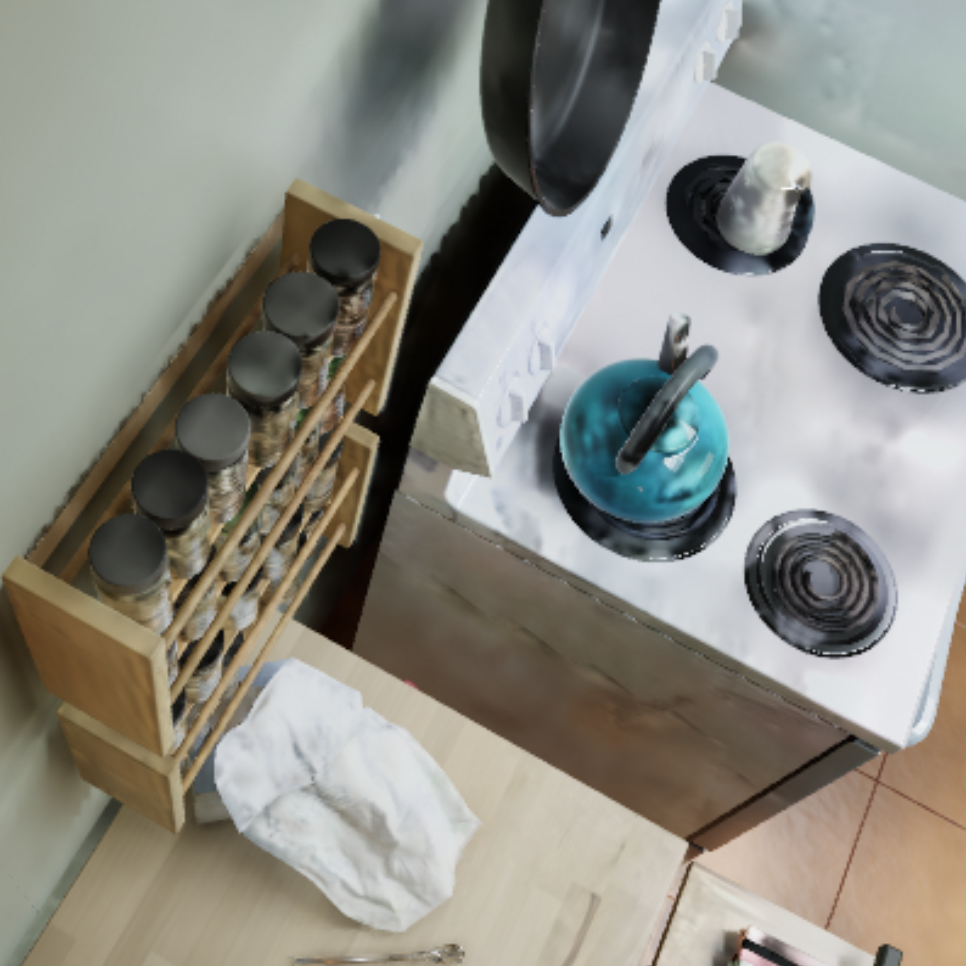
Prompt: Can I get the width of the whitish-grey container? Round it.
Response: 5 inches

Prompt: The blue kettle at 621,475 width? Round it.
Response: 7 inches

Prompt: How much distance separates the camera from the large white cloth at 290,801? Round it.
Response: 51 inches

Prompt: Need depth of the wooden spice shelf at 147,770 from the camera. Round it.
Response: 40 inches

